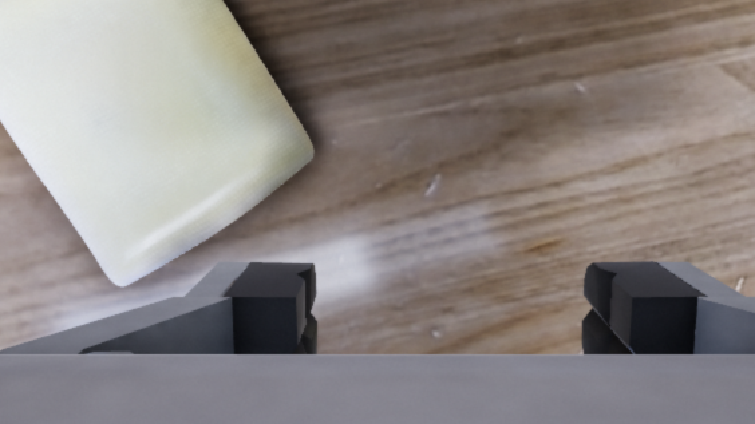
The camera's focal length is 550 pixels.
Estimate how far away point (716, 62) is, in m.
0.214
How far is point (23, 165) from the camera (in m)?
0.185
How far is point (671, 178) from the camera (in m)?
0.214
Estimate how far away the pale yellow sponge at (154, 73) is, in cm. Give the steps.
True span ~ 7.8 cm
Edge pixels: (25, 157), (235, 21)
Span in the image = sqrt((235 - 25)**2 + (157 - 21)**2) = 250 px
Distance from the camera = focal length * true span / span in the image = 550 * 7.8 / 250 = 17.2 cm
